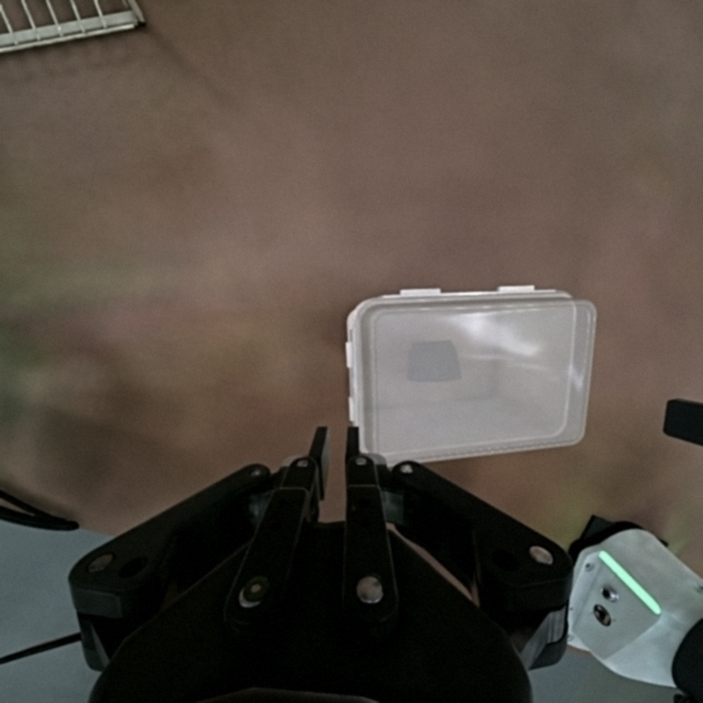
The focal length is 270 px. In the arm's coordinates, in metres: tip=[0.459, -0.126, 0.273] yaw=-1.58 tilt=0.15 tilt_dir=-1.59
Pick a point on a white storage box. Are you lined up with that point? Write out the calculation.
White storage box: pixel (470, 401)
Going straight down, the gripper lands at: (325, 372)
Error right in the picture ~ 0.117 m
Error up in the picture ~ -0.002 m
Picture right, in the arm's axes = (cos(yaw), sin(yaw)) = (cos(-1.58), sin(-1.58)) = (-0.009, -1.000)
Picture up, in the arm's axes = (-sin(yaw), cos(yaw)) = (1.000, -0.009)
Move = error right * picture right + error up * picture up = 0.117 * (-0.009, -1.000) + (-0.002) * (1.000, -0.009) = (-0.003, -0.117) m
New position = tip + move = (0.459, -0.126) + (-0.003, -0.117) = (0.456, -0.243) m
Distance to move = sqrt((-0.003)**2 + (-0.117)**2) = 0.117 m
Lined up (within 0.02 m)? 0.117 >= 0.02, so no
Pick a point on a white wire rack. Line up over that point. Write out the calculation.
White wire rack: pixel (73, 27)
Going straight down, the gripper lands at: (325, 372)
Error right in the picture ~ -0.220 m
Error up in the picture ~ 0.348 m
Picture right, in the arm's axes = (cos(yaw), sin(yaw)) = (cos(-1.58), sin(-1.58)) = (-0.009, -1.000)
Picture up, in the arm's axes = (-sin(yaw), cos(yaw)) = (1.000, -0.009)
Move = error right * picture right + error up * picture up = -0.220 * (-0.009, -1.000) + 0.348 * (1.000, -0.009) = (0.350, 0.217) m
New position = tip + move = (0.459, -0.126) + (0.350, 0.217) = (0.809, 0.091) m
Distance to move = sqrt(0.350**2 + 0.217**2) = 0.412 m
Lined up to begin with (within 0.02 m)? 0.412 >= 0.02, so no
